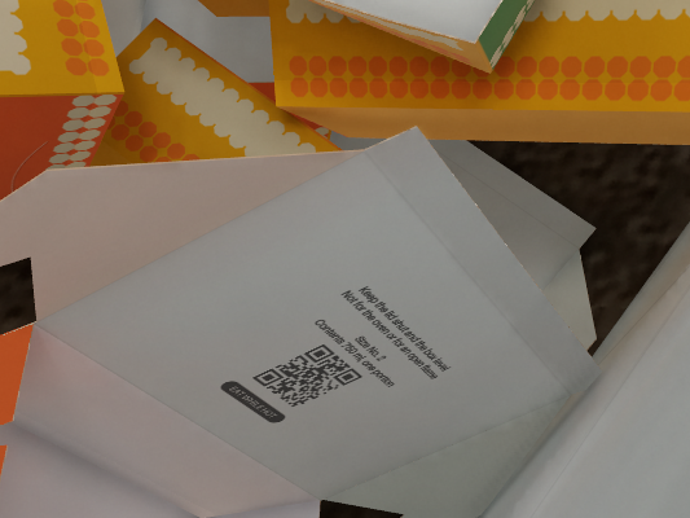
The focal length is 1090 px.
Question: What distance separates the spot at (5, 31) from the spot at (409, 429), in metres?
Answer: 0.196m

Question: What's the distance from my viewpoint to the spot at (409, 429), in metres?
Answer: 0.400m

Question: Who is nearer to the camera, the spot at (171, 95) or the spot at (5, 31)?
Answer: The spot at (5, 31)

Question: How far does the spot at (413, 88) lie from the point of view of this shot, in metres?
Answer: 0.379m

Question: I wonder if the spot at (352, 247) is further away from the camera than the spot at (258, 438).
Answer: No

